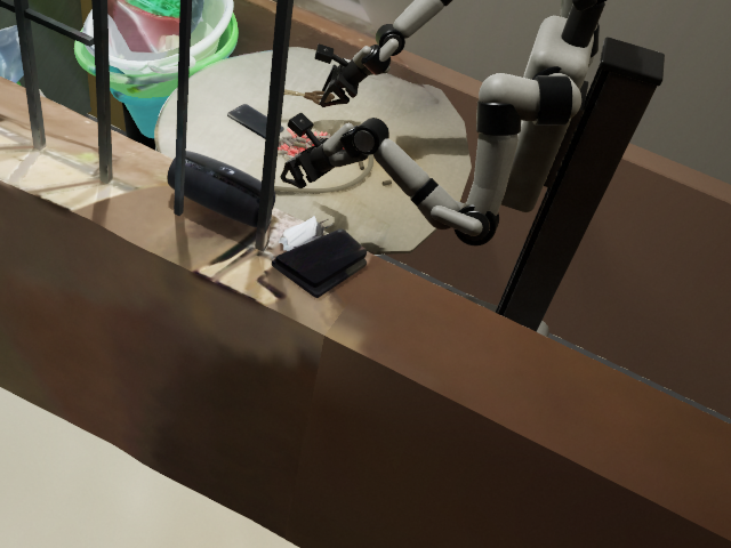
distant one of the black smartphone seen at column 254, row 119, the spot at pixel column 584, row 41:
the black smartphone seen at column 254, row 119
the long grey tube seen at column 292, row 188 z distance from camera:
6 feet
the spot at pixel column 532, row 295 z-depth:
7 feet
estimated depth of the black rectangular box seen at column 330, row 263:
5 feet
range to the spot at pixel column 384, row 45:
6 feet
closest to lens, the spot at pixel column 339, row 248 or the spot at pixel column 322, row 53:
the spot at pixel column 339, row 248
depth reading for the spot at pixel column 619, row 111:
6 feet
